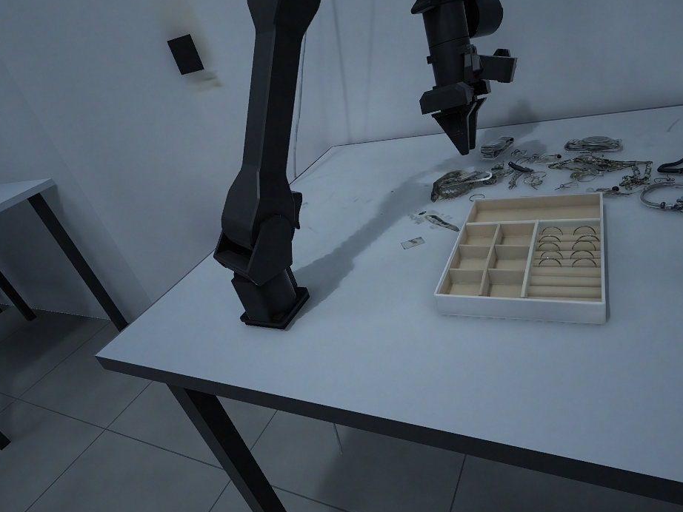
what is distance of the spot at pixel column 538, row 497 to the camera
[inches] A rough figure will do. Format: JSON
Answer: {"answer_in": 39}
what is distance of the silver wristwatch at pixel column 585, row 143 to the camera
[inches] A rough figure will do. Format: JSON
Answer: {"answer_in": 27}
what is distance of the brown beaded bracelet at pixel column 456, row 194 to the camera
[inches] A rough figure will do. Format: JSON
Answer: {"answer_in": 27}
